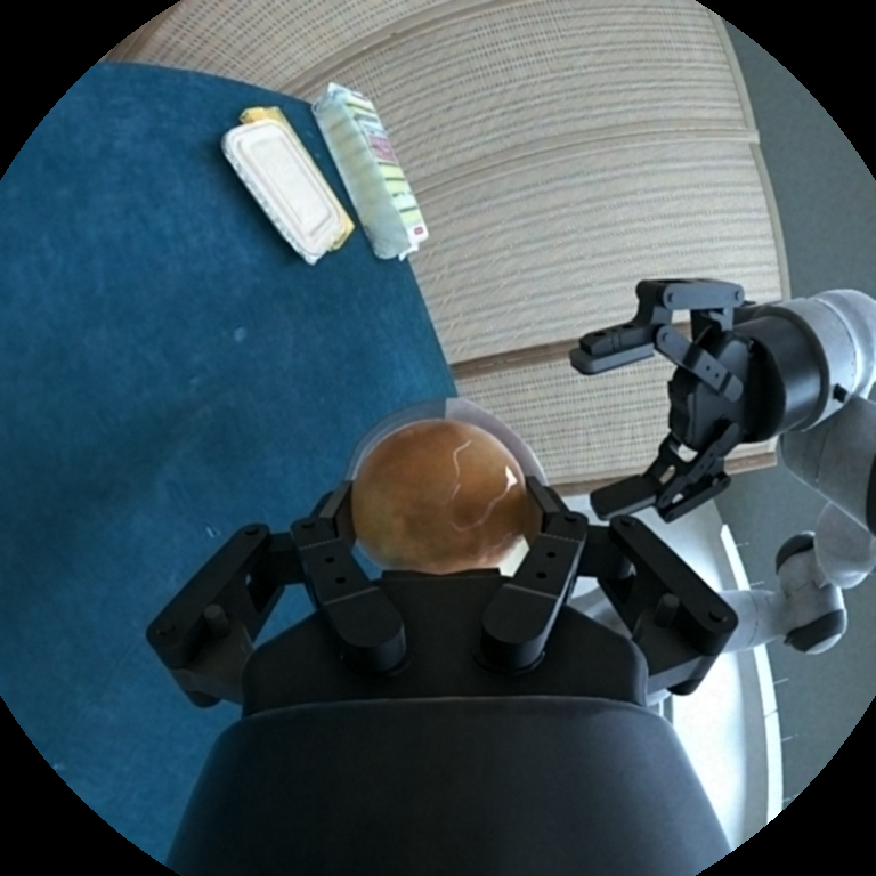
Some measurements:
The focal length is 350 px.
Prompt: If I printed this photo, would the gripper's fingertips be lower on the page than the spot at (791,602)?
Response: no

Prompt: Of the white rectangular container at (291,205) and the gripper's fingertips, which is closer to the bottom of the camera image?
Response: the gripper's fingertips

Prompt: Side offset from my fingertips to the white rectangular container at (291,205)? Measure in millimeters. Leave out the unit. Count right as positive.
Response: -161

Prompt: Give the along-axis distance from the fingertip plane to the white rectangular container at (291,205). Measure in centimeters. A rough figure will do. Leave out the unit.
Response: 22

